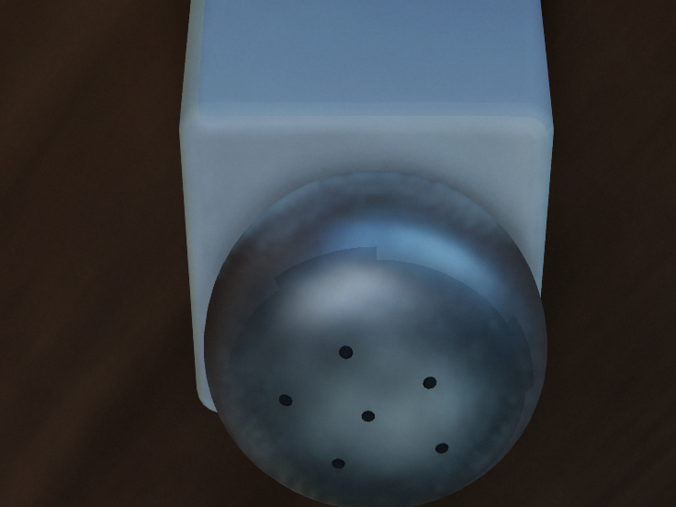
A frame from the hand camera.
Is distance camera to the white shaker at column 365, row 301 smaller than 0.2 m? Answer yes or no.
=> Yes
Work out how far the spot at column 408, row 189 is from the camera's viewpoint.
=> The estimated depth of the spot at column 408, row 189 from the camera is 0.094 m.
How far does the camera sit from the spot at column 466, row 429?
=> The spot at column 466, row 429 appears at a camera distance of 0.093 m.
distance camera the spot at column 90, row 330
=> From the lens, the spot at column 90, row 330 is about 0.177 m away.
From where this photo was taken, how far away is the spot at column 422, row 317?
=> The camera sees the spot at column 422, row 317 at a depth of 0.089 m.
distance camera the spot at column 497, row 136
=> The distance between the lens and the spot at column 497, row 136 is 0.102 m.
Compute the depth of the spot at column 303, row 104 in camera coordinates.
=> Looking through the camera, the spot at column 303, row 104 is about 0.103 m away.
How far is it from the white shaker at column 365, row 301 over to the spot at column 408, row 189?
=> The actual distance between the white shaker at column 365, row 301 and the spot at column 408, row 189 is close to 0.010 m.
